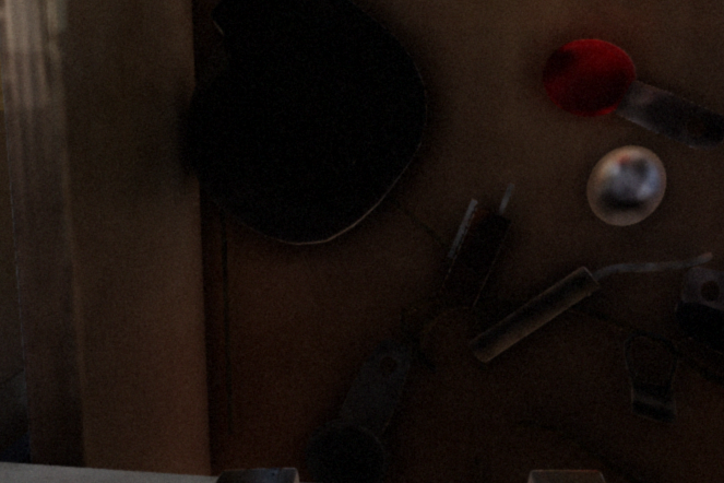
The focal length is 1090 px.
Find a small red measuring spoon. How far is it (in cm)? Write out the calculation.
Pixel: (601, 77)
Edges: (544, 65), (723, 116)
Apparent span = √((723 - 544)² + (116 - 65)²) = 186 px
Real span ≈ 4.9 cm
Distance from the camera = focal length × real span / apparent span = 1090 × 4.9 / 186 = 28.7 cm
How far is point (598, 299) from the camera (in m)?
0.305
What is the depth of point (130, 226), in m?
0.261
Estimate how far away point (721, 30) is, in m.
0.285
